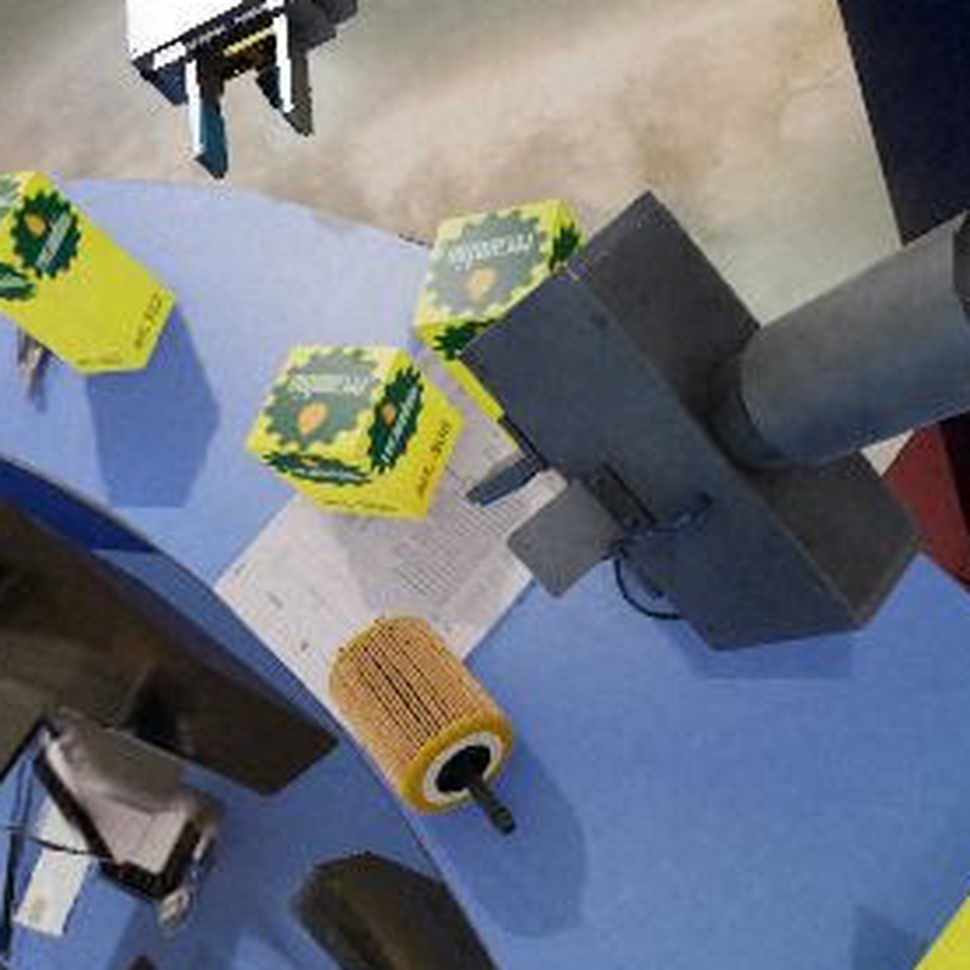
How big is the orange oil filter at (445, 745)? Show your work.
True span ≈ 13.3 cm
Opposite edges: (357, 636), (512, 829)
Span in the image = √((512 - 357)² + (829 - 636)²) = 248 px
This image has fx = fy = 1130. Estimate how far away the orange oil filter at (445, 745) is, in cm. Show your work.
Depth = focal length · true span / span in the image = 1130 · 13.3 / 248 = 60.6 cm
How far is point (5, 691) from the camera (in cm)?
108.4
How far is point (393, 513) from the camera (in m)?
0.711
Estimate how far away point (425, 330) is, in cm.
58.5
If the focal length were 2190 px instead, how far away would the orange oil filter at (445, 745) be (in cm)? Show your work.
Depth = focal length · true span / span in the image = 2190 · 13.3 / 248 = 117.4 cm
